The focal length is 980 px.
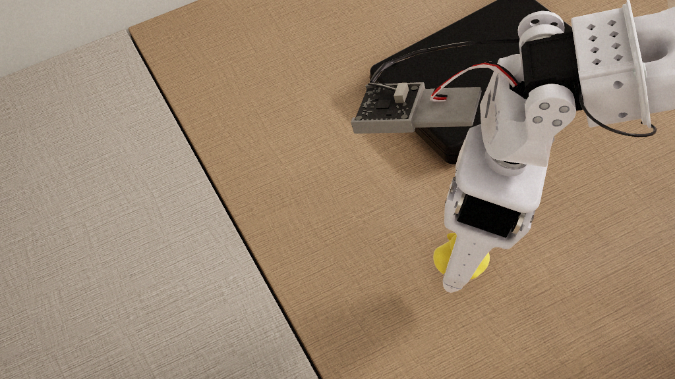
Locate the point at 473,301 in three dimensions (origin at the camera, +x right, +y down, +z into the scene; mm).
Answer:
(88, 72, 634)

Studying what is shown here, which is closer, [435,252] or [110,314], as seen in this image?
[435,252]

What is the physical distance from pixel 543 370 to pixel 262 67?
0.349m

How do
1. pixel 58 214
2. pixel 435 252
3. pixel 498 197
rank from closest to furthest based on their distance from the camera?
pixel 498 197 → pixel 435 252 → pixel 58 214

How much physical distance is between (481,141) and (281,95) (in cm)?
26.5

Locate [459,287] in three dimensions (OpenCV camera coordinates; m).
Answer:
(0.073, 0.060, 0.594)

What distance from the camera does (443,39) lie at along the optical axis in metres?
0.770

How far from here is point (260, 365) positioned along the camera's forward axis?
0.621m

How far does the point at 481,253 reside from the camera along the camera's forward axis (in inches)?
22.11

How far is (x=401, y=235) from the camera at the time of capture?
2.215 feet

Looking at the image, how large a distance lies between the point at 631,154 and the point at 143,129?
0.370 m

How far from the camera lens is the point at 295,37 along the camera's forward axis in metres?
0.823

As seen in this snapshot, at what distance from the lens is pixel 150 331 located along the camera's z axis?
0.648m

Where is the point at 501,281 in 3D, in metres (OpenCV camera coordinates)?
(0.107, 0.060, 0.641)

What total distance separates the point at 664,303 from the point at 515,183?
0.504ft

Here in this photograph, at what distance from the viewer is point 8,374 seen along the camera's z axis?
639 millimetres

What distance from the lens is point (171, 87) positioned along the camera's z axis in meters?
0.800

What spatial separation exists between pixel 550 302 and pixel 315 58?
295 mm

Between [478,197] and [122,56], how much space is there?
414mm

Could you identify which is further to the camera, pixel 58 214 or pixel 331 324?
pixel 58 214

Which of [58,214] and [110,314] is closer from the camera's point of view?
[110,314]

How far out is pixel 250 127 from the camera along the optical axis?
29.92 inches

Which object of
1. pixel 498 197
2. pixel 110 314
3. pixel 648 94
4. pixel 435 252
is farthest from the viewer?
pixel 110 314
